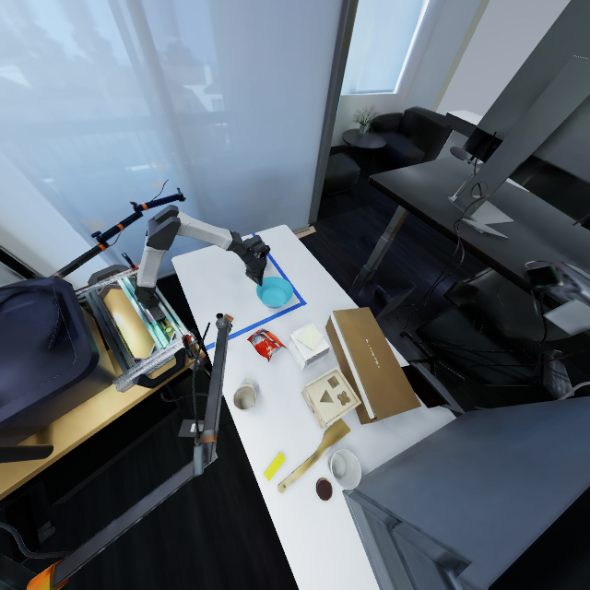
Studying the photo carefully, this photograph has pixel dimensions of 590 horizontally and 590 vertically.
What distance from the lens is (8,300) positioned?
25.62 inches

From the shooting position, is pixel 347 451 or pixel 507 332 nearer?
pixel 347 451

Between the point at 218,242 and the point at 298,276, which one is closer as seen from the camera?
the point at 218,242

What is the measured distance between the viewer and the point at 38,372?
547 mm

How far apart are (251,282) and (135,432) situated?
104.8cm

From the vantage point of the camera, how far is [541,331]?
1.14 m

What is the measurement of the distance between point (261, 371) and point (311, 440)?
0.31m

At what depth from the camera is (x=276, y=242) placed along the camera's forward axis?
1317 millimetres

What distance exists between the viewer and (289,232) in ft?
4.55

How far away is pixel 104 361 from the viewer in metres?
0.70

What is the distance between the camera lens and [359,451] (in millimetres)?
732

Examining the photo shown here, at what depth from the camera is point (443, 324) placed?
1.32m

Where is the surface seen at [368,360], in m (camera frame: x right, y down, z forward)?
(0.279, 0.251, 0.777)

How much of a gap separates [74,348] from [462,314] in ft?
6.35

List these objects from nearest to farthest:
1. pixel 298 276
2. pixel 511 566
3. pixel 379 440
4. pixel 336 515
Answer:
pixel 511 566
pixel 336 515
pixel 379 440
pixel 298 276

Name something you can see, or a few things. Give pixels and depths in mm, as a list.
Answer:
- red snack bag (265, 347): 841 mm
- blue bowl (278, 288): 1053 mm
- wooden spatula (340, 431): 756 mm
- cardboard box (358, 366): 753 mm

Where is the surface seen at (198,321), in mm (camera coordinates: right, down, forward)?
(-451, 123, 957)

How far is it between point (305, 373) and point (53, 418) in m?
0.82
